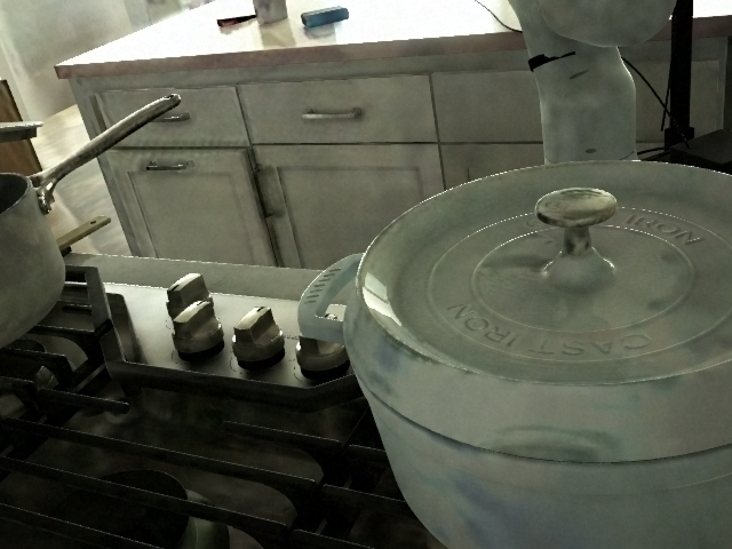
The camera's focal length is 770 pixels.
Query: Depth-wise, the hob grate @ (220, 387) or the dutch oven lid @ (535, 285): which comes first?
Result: The dutch oven lid.
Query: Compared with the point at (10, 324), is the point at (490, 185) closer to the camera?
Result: Yep.
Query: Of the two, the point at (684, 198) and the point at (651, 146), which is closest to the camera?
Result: The point at (684, 198).
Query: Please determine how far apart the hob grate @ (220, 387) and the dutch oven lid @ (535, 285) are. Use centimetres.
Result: Around 27.3 centimetres.
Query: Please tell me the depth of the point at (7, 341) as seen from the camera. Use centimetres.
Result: Around 64.3 centimetres.
